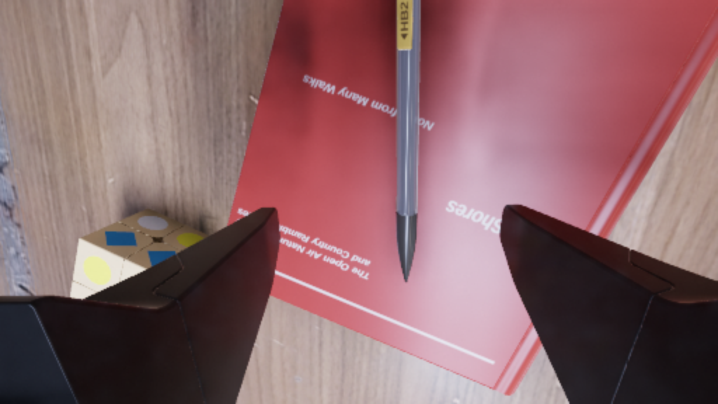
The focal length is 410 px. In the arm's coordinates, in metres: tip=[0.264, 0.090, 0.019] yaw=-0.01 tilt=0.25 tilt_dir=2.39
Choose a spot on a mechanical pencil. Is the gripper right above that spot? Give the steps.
Mechanical pencil: at (410, 48)
Where the gripper would land: (404, 182)
Offset right in the image ≈ 0.002 m
Offset up in the image ≈ 0.049 m
Image right, in the arm's axes = (cos(yaw), sin(yaw)) = (cos(-0.01), sin(-0.01)) = (1.000, -0.010)
Image up, in the arm's axes = (-sin(yaw), cos(yaw)) = (0.010, 1.000)
Move = offset right · image right + offset up · image up = 0.002 · (1.000, -0.010) + 0.049 · (0.010, 1.000) = (0.002, 0.049) m
Goal = tip + move = (0.264, 0.090) + (0.002, 0.049) = (0.266, 0.139) m
Distance to move = √(0.002² + 0.049²) = 0.049 m
Lined up (within 0.02 m)? 0.049 ≥ 0.02, so no
